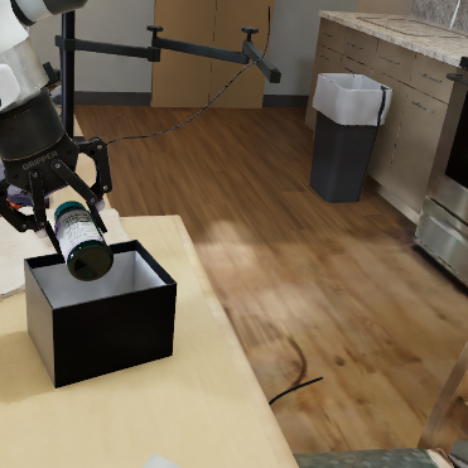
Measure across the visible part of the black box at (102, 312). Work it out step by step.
Physical span ~ 19.2 cm
Endpoints: (27, 325), (176, 300)
Span in pixels = sqrt((176 - 27)**2 + (325 - 300)**2) = 151 px
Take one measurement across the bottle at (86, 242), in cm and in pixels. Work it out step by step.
Physical span ~ 4.9 cm
Endpoints: (63, 254), (103, 234)
Span in pixels = sqrt((103 - 63)**2 + (254 - 234)**2) = 45 px
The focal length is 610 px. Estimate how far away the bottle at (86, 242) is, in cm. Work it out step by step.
Distance from the camera = focal length * physical span / span in pixels = 610 * 4.9 / 45 = 66.4 cm
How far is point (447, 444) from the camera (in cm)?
111.7
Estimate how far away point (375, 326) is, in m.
2.231
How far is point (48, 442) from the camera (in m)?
0.628
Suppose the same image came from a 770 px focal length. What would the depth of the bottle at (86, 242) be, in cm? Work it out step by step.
Distance from the camera = focal length * physical span / span in pixels = 770 * 4.9 / 45 = 83.8 cm
